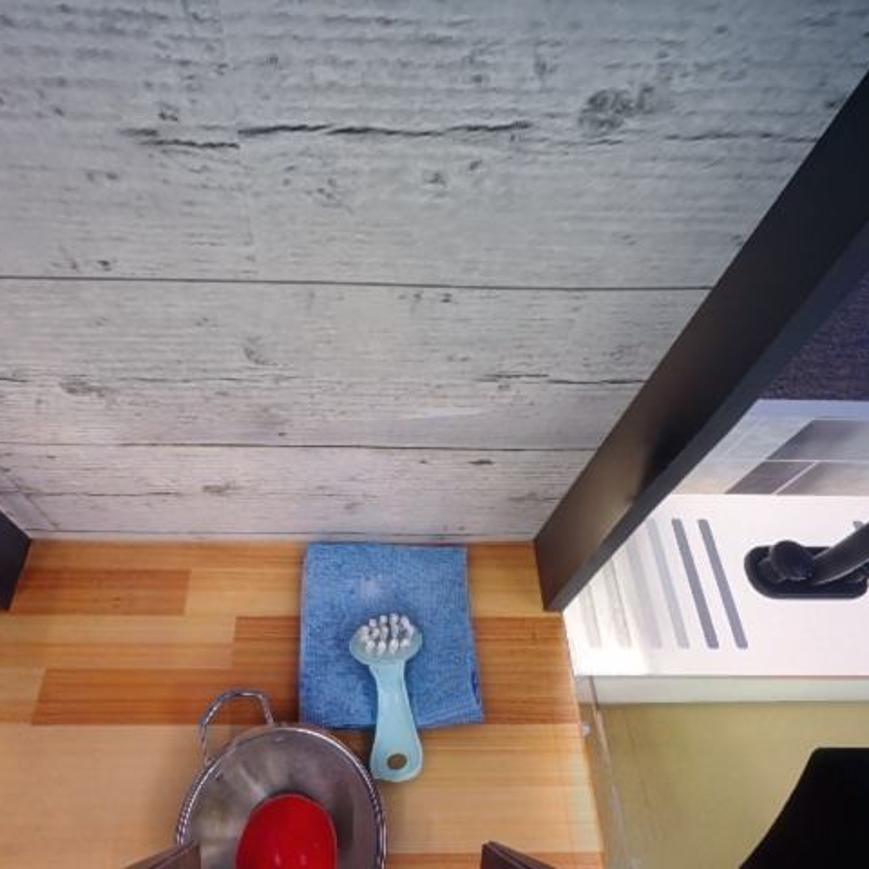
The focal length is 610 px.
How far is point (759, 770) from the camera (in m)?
0.42
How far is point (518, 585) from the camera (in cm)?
38.1
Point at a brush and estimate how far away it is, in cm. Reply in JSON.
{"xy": [386, 667], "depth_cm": 33.2}
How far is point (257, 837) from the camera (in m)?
0.27
